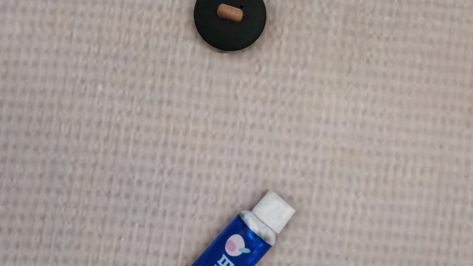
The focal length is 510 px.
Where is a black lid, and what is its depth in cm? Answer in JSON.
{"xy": [223, 17], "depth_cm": 42.2}
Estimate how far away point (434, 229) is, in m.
0.455
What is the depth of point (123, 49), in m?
0.436
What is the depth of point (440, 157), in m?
0.458
